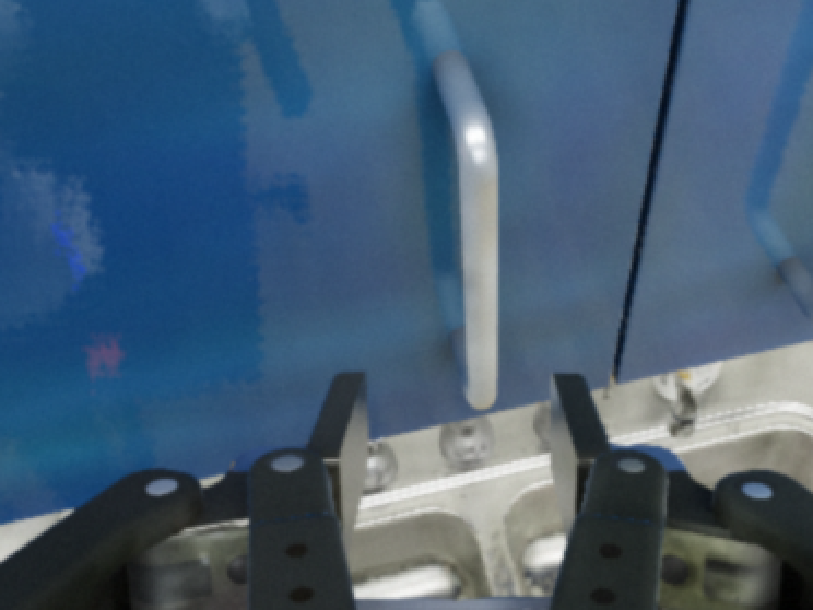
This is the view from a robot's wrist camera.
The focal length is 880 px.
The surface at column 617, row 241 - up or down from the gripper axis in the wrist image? up
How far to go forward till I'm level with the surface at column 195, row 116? 0.5 inches
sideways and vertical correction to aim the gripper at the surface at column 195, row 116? 2.2 inches left; 2.4 inches up
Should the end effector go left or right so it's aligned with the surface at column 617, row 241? right
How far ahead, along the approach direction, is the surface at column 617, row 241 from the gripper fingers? 2.7 inches
